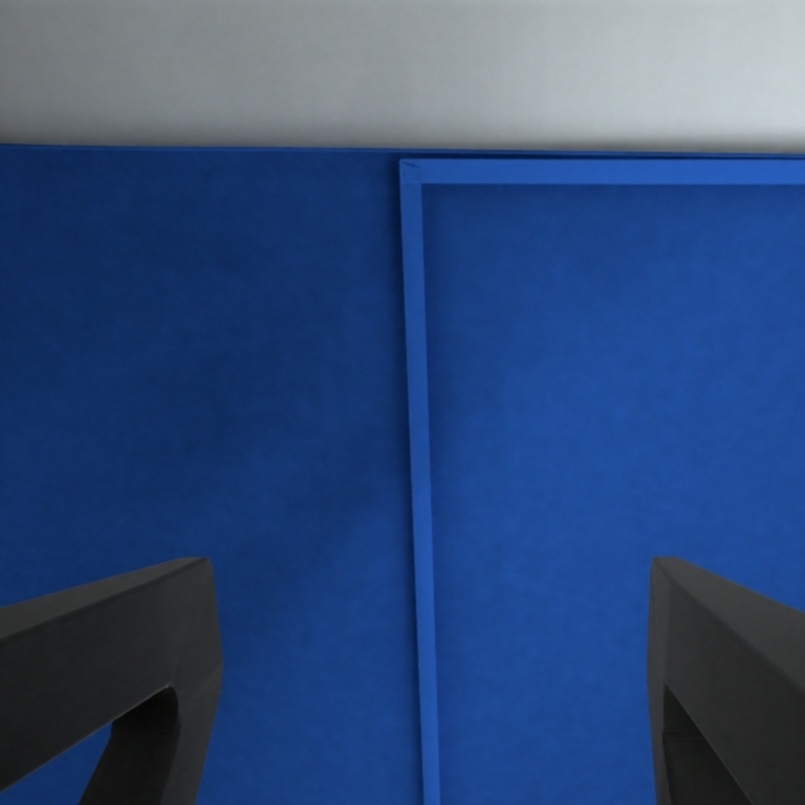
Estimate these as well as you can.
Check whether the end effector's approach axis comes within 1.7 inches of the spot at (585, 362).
yes
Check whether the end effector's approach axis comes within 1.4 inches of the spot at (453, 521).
yes
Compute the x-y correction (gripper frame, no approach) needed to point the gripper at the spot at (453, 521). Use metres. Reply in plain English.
The in-plane displacement from the gripper axis to the spot at (453, 521) amounts to 0.002 metres to the left and 0.020 metres down.
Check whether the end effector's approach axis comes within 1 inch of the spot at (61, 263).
no
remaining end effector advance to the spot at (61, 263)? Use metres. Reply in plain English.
The along-axis distance from the fingertips to the spot at (61, 263) works out to 0.057 metres.
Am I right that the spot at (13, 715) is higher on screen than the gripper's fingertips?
No.
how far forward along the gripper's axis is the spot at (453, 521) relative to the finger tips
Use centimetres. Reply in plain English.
In the gripper's forward direction, the gap from the tips to the spot at (453, 521) measures 6.0 centimetres.
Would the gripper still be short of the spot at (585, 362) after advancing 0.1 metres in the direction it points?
no
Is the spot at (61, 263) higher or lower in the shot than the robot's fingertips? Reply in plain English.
The spot at (61, 263) is higher in the shot.
